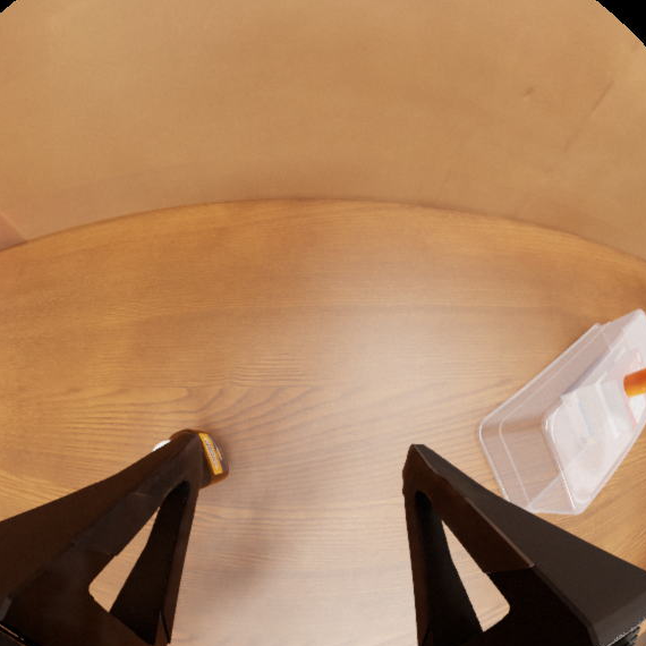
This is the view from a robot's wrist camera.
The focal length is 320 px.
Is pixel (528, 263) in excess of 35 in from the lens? No
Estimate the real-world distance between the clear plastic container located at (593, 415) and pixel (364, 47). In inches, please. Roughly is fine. 16
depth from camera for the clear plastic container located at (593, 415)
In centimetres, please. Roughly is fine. 23
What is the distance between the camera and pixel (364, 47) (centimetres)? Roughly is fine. 22
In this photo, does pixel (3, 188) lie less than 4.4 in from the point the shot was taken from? No
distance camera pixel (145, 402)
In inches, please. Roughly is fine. 12
